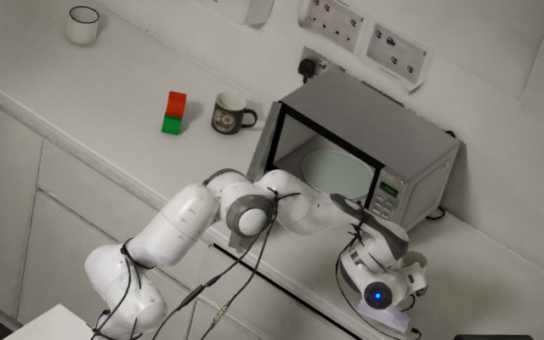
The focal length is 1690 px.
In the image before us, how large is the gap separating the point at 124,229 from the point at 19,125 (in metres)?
0.43

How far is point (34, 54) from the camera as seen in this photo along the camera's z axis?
492.6cm

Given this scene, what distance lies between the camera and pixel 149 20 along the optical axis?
201.55 inches

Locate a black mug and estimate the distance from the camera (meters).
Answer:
(229, 110), 4.751 meters

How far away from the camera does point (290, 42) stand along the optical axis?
4.82 metres

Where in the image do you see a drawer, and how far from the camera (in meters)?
(87, 201), 4.733 meters

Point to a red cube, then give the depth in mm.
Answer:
(172, 108), 4723 mm

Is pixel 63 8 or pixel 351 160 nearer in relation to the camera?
pixel 351 160

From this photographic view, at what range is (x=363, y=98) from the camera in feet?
15.20

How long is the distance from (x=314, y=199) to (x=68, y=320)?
0.78 metres

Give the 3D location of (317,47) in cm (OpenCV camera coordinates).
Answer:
(12.9, -34.7, 476.9)

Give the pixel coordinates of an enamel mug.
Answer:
[80, 19]

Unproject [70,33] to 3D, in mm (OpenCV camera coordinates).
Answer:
(-599, -405, 5004)

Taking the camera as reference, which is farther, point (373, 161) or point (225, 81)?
point (225, 81)

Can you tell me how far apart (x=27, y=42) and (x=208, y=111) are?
1.906ft

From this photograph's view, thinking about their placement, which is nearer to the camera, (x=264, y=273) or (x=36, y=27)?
(x=264, y=273)

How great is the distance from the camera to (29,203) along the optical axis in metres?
4.89

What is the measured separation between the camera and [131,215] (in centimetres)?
464.8

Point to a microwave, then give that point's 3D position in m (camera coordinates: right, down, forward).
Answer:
(303, 126), at (0.086, -0.122, 4.693)

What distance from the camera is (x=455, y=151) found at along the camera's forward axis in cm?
457.2

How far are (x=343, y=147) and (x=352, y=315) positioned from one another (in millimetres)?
463

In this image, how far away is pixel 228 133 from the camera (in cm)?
480.4
